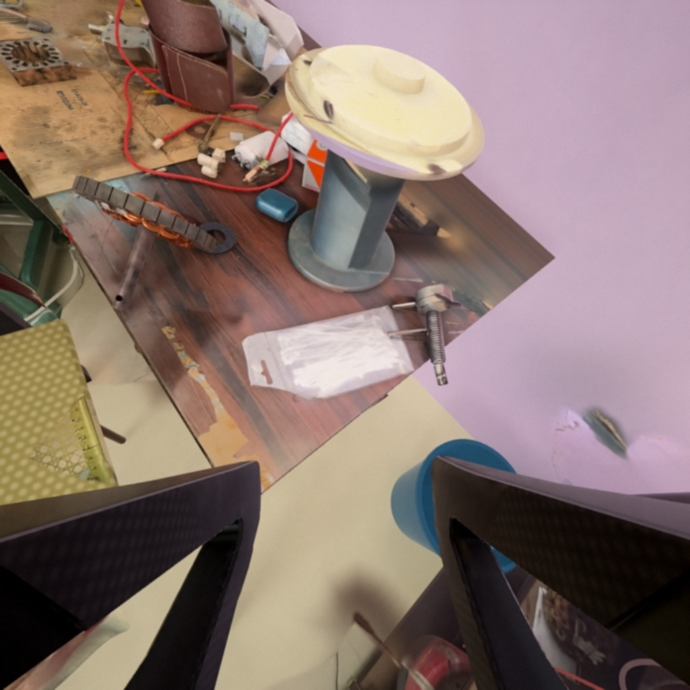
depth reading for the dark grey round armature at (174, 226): 29.3 cm.
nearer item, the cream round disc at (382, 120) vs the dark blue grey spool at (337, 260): The cream round disc.
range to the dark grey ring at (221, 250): 40.2 cm.
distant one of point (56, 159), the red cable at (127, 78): The red cable at (127, 78).
